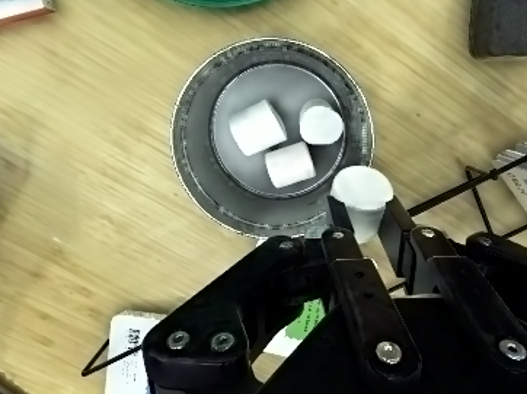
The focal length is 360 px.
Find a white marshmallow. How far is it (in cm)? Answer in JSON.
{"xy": [355, 186], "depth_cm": 16.6}
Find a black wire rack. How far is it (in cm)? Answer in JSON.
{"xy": [469, 185], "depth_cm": 24.7}
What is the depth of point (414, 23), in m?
0.27
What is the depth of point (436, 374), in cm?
7.5
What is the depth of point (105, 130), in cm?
28.0
